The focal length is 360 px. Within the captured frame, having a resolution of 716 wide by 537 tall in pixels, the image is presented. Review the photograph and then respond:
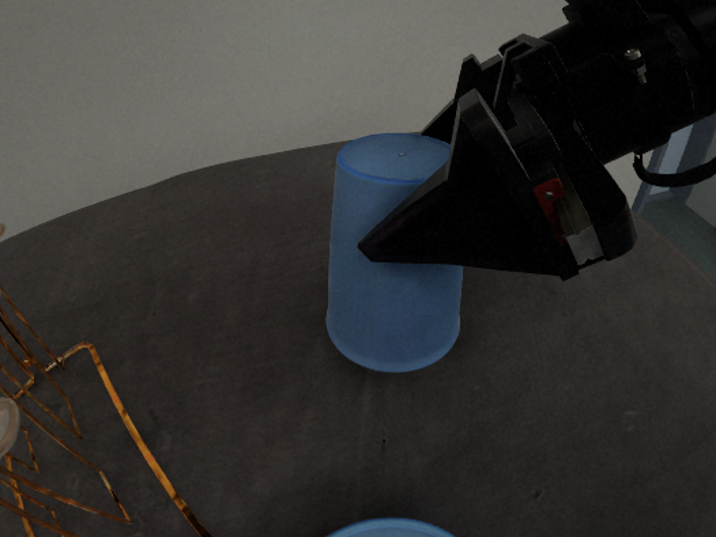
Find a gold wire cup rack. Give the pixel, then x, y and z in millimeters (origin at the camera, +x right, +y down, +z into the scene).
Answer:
(6,420), at (-102, 43, 62)

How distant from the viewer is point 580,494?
0.531ft

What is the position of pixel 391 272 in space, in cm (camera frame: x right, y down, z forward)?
(1.4, 0.2, 15.4)

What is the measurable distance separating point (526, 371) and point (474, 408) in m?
0.052

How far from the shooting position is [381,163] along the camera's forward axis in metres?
0.145

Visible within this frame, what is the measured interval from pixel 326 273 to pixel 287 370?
0.337 feet

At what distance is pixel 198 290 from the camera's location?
30.8 cm

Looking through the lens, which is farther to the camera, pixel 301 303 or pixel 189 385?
pixel 301 303

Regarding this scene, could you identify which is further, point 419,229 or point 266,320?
point 266,320

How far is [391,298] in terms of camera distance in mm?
162

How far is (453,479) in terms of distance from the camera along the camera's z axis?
0.182 metres

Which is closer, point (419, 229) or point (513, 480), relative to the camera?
point (419, 229)

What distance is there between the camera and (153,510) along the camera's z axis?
0.163m

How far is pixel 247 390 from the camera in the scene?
0.232 m

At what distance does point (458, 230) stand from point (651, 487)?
0.227m

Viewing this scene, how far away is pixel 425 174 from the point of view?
137mm

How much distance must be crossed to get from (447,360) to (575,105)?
195mm

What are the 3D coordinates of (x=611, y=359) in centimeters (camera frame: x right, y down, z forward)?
(20.4, 7.3, 23.4)
